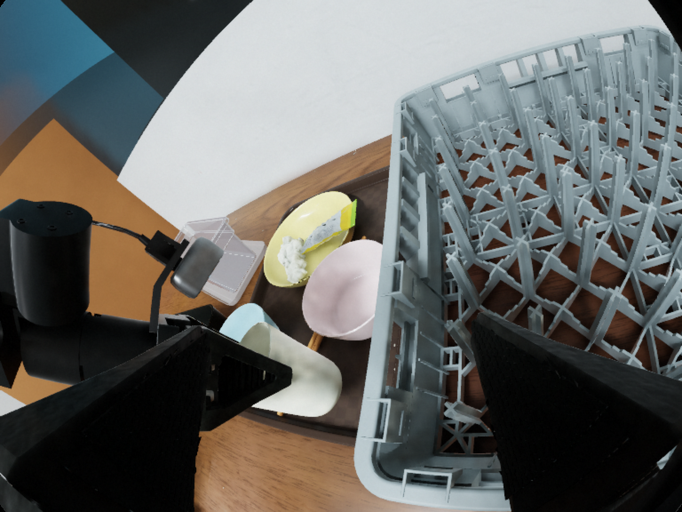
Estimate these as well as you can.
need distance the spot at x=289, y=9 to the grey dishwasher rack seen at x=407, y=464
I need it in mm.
Roughly 616 mm
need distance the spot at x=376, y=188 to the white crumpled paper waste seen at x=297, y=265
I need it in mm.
Roughly 182 mm
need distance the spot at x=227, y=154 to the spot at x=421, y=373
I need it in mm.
Roughly 679 mm
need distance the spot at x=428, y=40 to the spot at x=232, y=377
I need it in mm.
Roughly 536 mm
